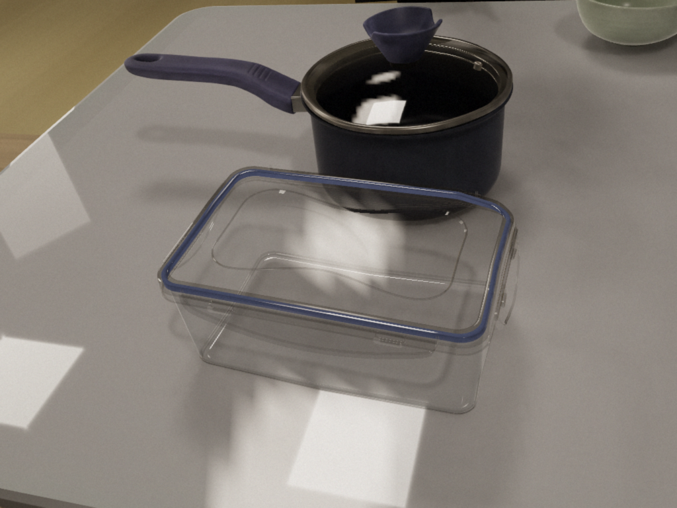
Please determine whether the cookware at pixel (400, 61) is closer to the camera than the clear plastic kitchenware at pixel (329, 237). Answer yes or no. no
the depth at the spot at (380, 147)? 477 millimeters
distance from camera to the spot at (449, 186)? 499 millimeters
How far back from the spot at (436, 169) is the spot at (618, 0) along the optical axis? 289 millimeters
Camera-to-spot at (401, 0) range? 1000 millimeters
